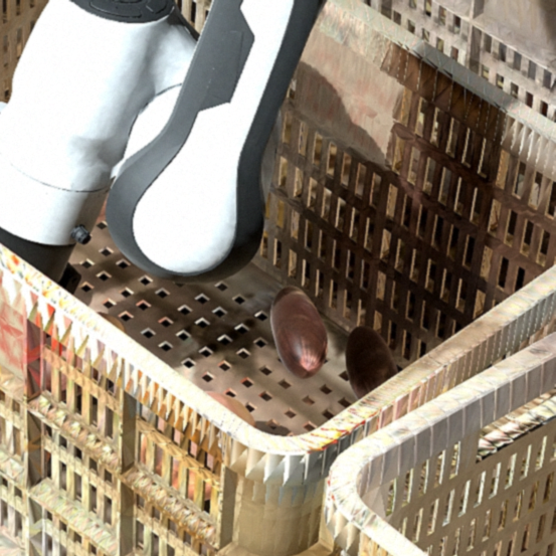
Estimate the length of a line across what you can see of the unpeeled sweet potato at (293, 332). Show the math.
Real size ≈ 3.7 cm
Edge pixels: (274, 339), (323, 323)
Apparent size = √((323 - 274)² + (339 - 323)²) = 52 px
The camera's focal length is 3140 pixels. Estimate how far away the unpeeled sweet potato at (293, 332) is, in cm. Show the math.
Distance = focal length · real size / apparent size = 3140 · 3.7 / 52 = 223.4 cm
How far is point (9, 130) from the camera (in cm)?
205.1
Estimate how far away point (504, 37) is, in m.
2.286
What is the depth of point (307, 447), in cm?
183.1
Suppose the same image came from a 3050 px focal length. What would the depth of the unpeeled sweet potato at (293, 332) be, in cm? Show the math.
Distance = focal length · real size / apparent size = 3050 · 3.7 / 52 = 217.0 cm
